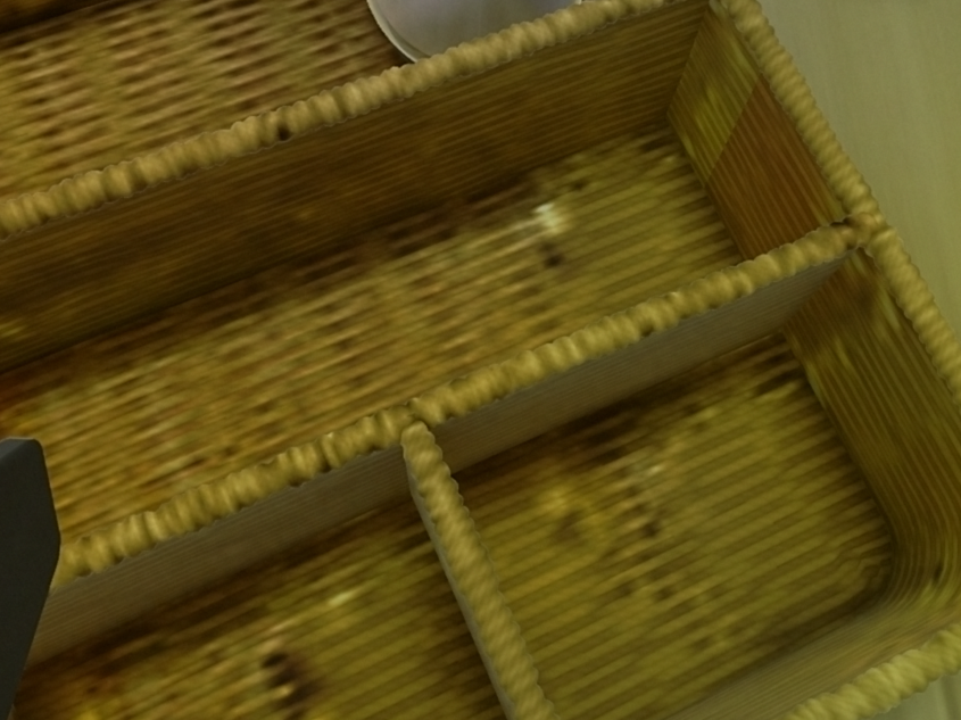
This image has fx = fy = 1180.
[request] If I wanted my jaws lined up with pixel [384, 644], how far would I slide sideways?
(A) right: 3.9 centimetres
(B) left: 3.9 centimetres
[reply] (B) left: 3.9 centimetres
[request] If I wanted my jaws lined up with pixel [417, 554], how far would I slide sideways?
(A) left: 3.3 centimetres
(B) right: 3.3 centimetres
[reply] (A) left: 3.3 centimetres
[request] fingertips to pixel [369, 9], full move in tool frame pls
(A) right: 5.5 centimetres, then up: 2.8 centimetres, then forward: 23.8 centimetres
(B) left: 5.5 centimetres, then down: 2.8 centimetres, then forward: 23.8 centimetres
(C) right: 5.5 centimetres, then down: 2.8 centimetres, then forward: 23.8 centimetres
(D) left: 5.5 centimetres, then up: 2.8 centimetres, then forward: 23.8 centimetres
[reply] (B) left: 5.5 centimetres, then down: 2.8 centimetres, then forward: 23.8 centimetres
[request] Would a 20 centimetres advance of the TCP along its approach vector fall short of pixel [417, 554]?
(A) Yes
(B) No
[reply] (B) No
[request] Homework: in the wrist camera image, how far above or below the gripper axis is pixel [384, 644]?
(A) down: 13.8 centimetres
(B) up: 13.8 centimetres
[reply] (A) down: 13.8 centimetres
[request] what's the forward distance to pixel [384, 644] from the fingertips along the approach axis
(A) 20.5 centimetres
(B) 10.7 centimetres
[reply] (B) 10.7 centimetres
